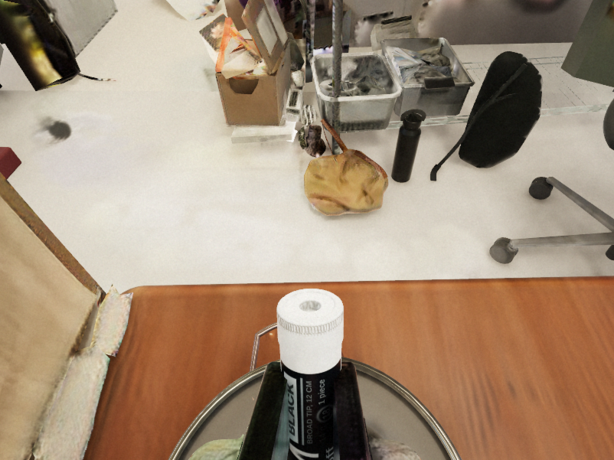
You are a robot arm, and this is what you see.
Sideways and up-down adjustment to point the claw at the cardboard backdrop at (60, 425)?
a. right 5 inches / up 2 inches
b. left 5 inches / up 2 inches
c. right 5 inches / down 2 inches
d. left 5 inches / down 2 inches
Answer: d
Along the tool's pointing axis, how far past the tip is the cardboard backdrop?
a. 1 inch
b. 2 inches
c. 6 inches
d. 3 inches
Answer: b
